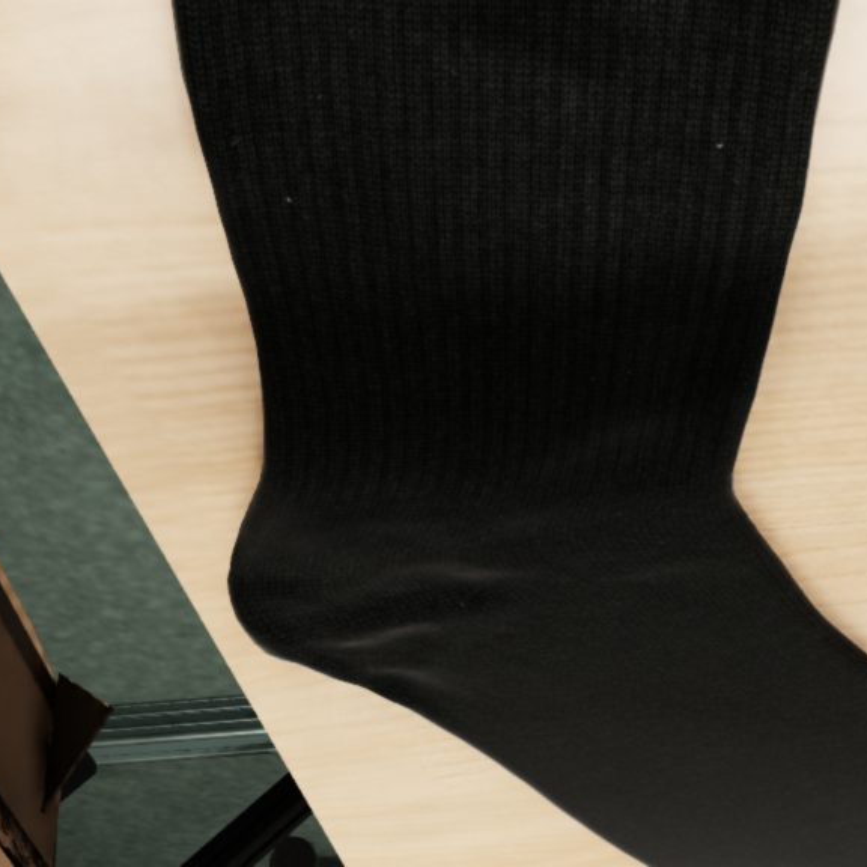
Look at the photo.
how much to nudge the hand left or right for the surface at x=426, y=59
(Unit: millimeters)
About 14 mm to the left.

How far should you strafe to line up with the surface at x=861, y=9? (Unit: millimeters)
Close to 36 mm to the right.

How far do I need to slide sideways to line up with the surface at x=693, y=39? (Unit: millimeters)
17 mm to the right, more or less.

